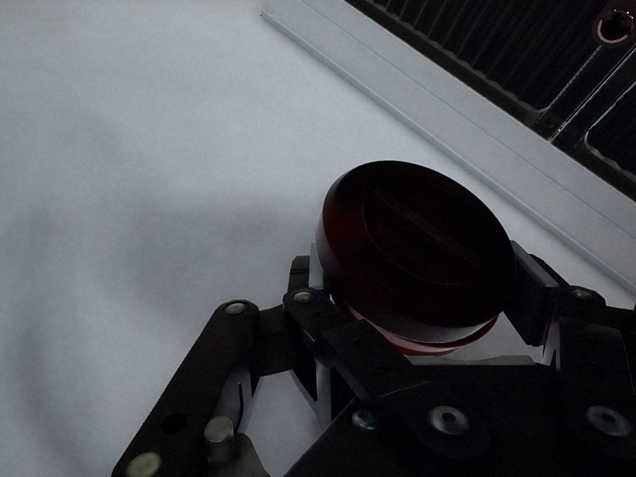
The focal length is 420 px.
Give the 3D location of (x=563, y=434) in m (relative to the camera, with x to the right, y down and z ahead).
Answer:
(0.041, 0.033, 0.070)

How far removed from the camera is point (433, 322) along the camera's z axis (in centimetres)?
11.7

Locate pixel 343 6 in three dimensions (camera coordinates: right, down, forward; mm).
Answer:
(18, -160, 290)

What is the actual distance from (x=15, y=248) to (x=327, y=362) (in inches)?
5.47

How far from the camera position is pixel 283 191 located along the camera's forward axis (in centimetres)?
22.6

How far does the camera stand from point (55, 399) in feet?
0.448

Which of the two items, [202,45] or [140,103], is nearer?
[140,103]

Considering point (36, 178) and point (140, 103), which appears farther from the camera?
point (140, 103)

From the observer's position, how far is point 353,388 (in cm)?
8.4

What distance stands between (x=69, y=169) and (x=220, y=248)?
78 mm

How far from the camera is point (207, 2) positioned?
327 millimetres

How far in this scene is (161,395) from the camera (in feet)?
0.278

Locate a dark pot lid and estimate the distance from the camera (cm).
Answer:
(441, 248), 13.5 cm

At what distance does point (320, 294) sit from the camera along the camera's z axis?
0.119m

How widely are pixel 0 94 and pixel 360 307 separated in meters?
0.210

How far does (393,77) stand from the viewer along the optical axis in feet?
0.959

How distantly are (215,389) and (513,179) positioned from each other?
25.0 centimetres

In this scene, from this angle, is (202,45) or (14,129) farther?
(202,45)
